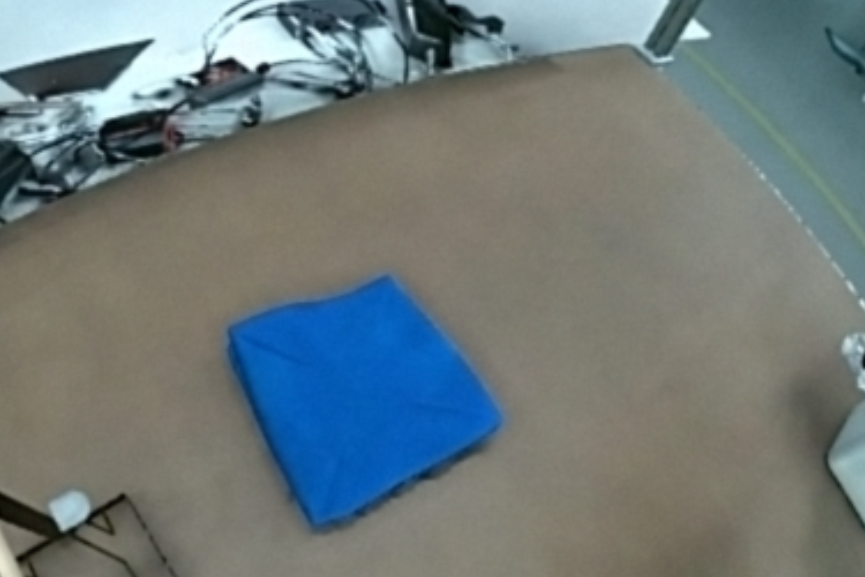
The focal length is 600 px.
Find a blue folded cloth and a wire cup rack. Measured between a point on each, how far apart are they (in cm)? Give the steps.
Blue folded cloth: at (365, 430), depth ~ 49.5 cm
Wire cup rack: at (17, 513), depth ~ 33.0 cm
Difference in the image plane ~ 22.8 cm
Depth difference = 49.5 - 33.0 = 16.5 cm
Total distance = sqrt(difference in the image plane**2 + depth difference**2) = sqrt(22.8**2 + 16.5**2) = 28.1 cm
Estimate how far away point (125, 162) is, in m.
0.63
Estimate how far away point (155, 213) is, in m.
0.58
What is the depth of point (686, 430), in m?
0.59
